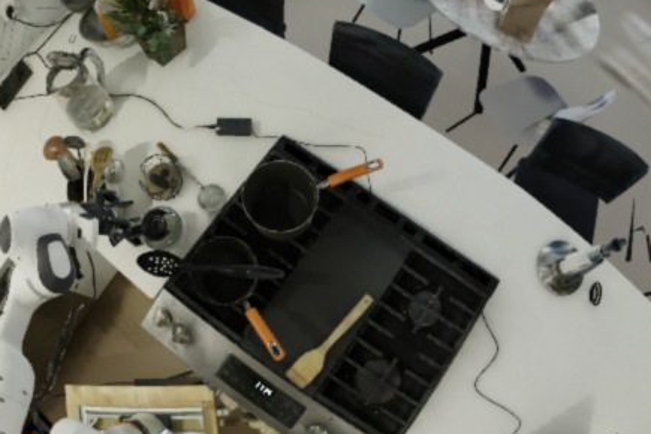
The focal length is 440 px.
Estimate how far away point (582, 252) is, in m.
1.094
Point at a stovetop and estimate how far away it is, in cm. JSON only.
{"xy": [358, 421], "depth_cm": 103.8}
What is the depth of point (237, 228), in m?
1.169
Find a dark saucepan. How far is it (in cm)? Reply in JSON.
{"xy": [288, 195], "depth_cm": 120.4}
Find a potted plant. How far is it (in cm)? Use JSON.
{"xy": [150, 33], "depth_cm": 117.4}
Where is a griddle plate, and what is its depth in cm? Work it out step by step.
Position in the image: (301, 324)
Edge pixels: (275, 371), (381, 222)
Span in the image = sqrt((381 - 275)^2 + (371 - 222)^2) = 183 px
Real span ≈ 49.2 cm
Depth = focal length * real span / span in the image = 440 * 49.2 / 183 = 118.3 cm
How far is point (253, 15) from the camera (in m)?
1.755
